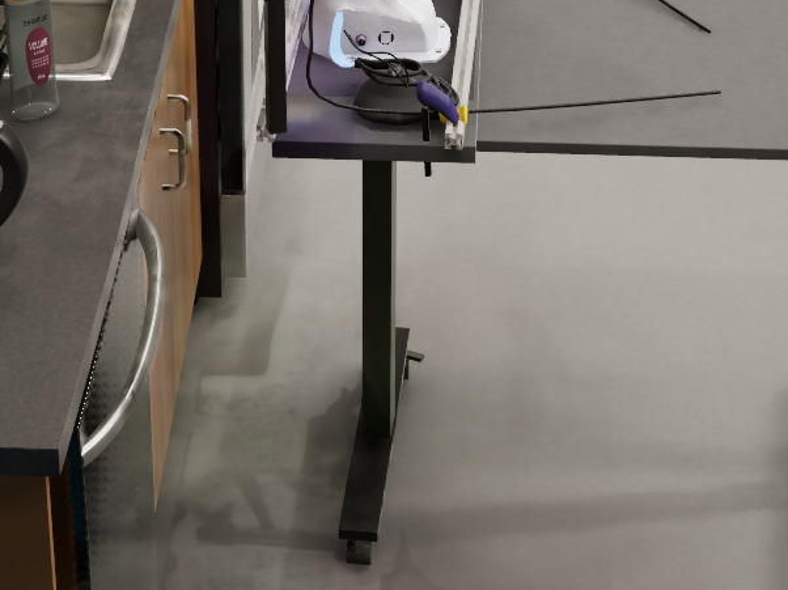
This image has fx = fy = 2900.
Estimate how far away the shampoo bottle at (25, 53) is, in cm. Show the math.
True span: about 6.5 cm
Opposite edges: (8, 54), (54, 52)
Apparent span = sqrt((54 - 8)^2 + (54 - 52)^2) = 46 px
Depth = focal length * true span / apparent span = 2900 * 6.5 / 46 = 409.8 cm
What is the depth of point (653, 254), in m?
5.350
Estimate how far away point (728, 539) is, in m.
4.610
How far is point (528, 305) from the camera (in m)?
5.189
